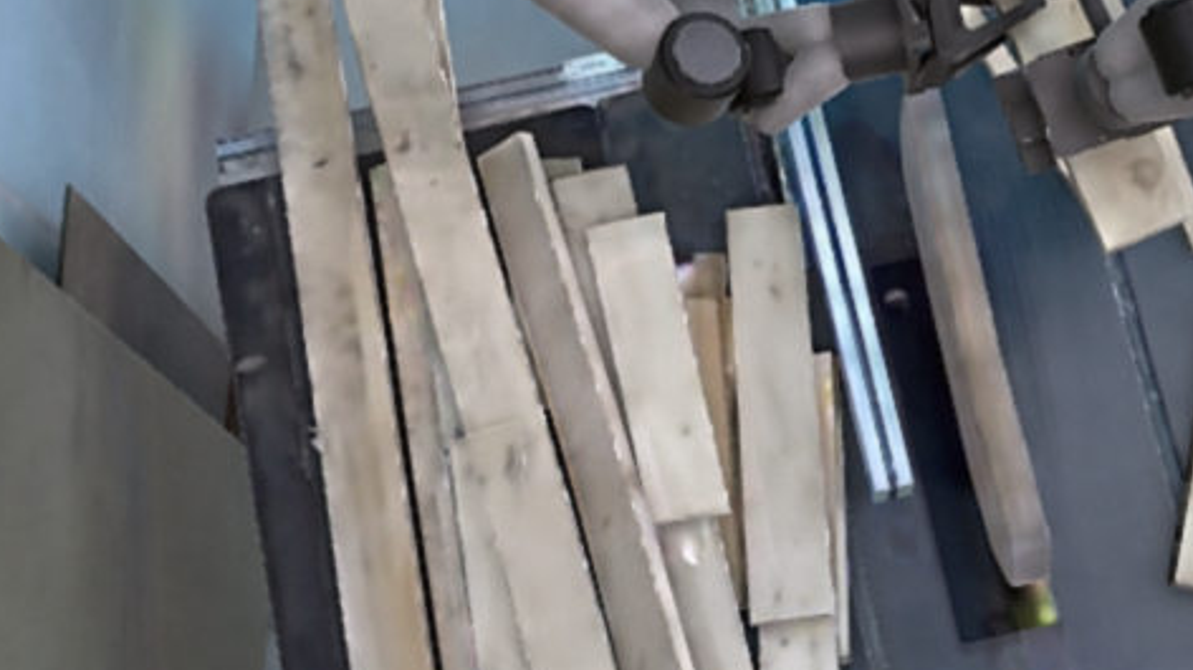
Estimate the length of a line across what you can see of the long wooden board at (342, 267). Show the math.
Physical size ≈ 6.3 cm
Edges: (296, 274), (373, 263)
Apparent size = √((373 − 296)² + (274 − 263)²) = 78 px
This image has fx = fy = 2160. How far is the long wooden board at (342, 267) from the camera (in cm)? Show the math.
Depth = focal length × physical size ÷ apparent size = 2160 × 6.3 ÷ 78 = 174.5 cm
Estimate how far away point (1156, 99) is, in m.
1.274
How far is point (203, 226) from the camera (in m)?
2.457
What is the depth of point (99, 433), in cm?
184.6
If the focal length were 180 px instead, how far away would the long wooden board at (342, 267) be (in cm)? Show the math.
Depth = focal length × physical size ÷ apparent size = 180 × 6.3 ÷ 78 = 14.5 cm
